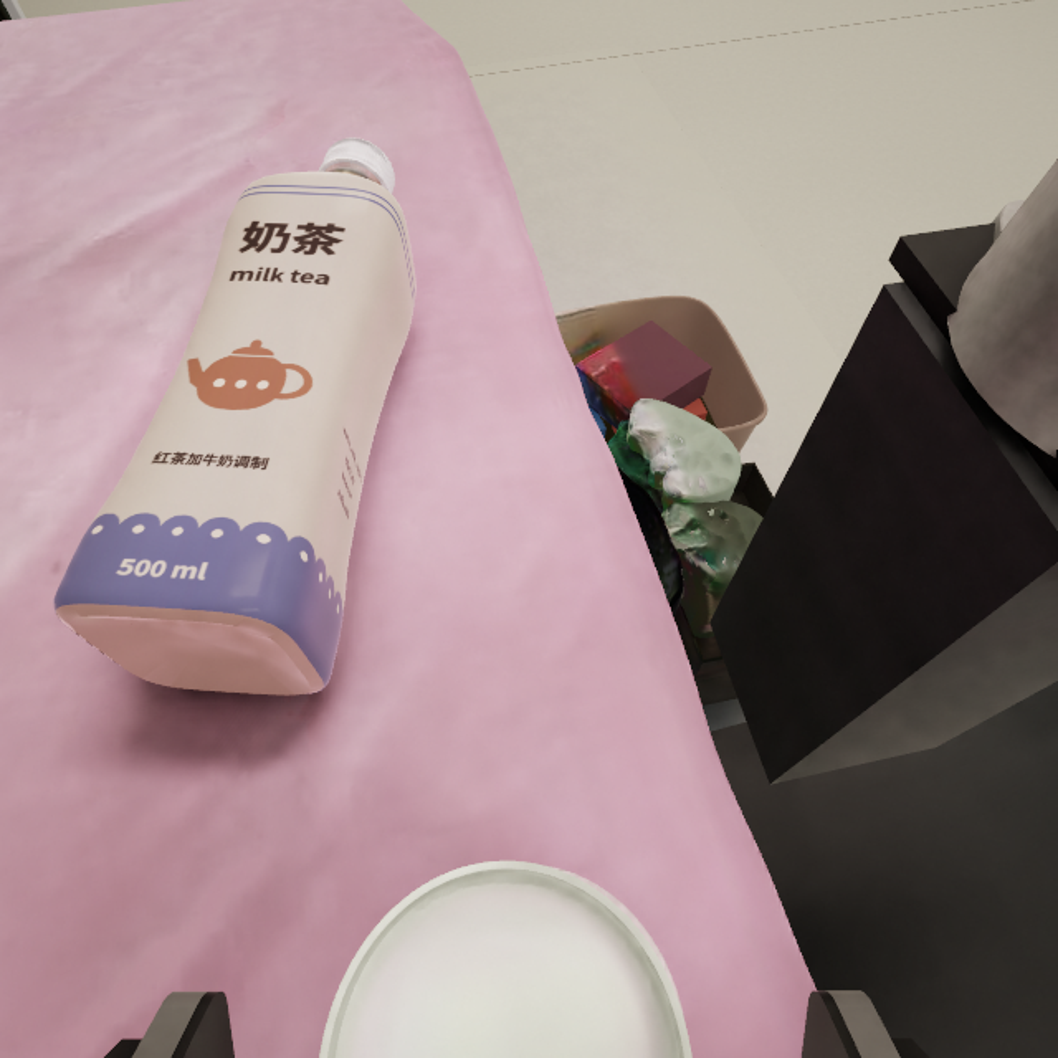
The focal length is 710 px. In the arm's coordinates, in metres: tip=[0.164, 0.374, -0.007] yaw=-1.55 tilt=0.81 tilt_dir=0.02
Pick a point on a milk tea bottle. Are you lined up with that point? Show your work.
Milk tea bottle: at (286, 379)
Spot straight below the gripper: (518, 1000)
Error right in the picture ≈ -0.068 m
Error up in the picture ≈ 0.149 m
Picture right, in the arm's axes = (cos(yaw), sin(yaw)) = (cos(-1.55), sin(-1.55)) = (0.021, -1.000)
Picture up, in the arm's axes = (-sin(yaw), cos(yaw)) = (1.000, 0.021)
Move = error right × picture right + error up × picture up = -0.068 × (0.021, -1.000) + 0.149 × (1.000, 0.021) = (0.148, 0.071) m
Goal = tip + move = (0.164, 0.374) + (0.148, 0.071) = (0.312, 0.445) m
Distance to move = √(0.148² + 0.071²) = 0.164 m
Lined up (within 0.02 m)? 0.164 ≥ 0.02, so no
